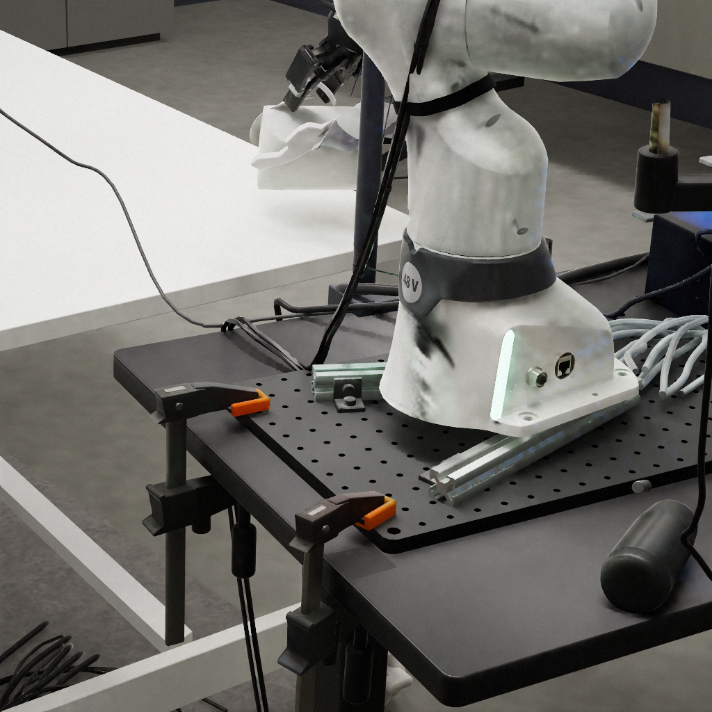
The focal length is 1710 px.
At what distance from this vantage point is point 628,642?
1224mm

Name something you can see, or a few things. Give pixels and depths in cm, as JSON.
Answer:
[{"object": "coiled grey cable", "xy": [681, 324], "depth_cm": 165.2}]

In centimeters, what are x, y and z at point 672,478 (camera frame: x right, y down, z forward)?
(26.2, 10.2, 142.0)

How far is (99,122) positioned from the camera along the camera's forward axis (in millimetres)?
2572

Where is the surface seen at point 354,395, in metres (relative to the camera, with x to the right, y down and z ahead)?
(-0.002, 0.035, 1.506)

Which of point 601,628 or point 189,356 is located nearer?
point 601,628

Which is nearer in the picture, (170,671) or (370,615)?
(370,615)

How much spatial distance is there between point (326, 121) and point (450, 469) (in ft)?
2.930

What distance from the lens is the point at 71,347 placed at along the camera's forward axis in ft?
11.900

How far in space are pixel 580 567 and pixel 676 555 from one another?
0.081 meters

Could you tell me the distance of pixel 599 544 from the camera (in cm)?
132.4

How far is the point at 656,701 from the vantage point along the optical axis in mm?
2537

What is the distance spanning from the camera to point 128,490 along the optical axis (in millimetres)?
3062

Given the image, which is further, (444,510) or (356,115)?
(356,115)

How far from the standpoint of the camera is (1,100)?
266.0 centimetres

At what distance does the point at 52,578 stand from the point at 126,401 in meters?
0.675

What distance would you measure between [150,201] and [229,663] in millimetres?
623

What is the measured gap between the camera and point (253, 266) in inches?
80.62
